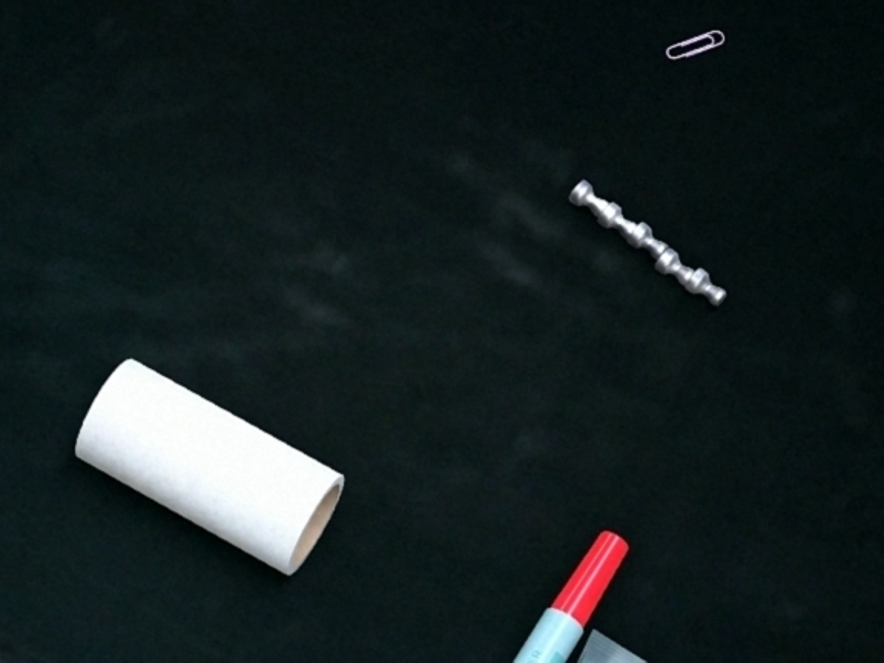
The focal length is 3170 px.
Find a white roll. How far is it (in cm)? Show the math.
Position in the image: (261, 508)
Opposite edges: (93, 402), (323, 529)
Apparent span = √((323 - 93)² + (529 - 402)²) = 263 px
True span ≈ 10.9 cm
Distance from the camera = focal length · true span / apparent span = 3170 · 10.9 / 263 = 131.4 cm
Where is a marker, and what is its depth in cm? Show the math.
Position in the image: (565, 633)
Opposite edges: (531, 632), (569, 656)
Apparent span = √((569 - 531)² + (656 - 632)²) = 45 px
True span ≈ 1.8 cm
Distance from the camera = focal length · true span / apparent span = 3170 · 1.8 / 45 = 126.8 cm
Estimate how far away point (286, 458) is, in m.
1.262
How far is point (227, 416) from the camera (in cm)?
127.4
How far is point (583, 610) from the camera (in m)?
1.268
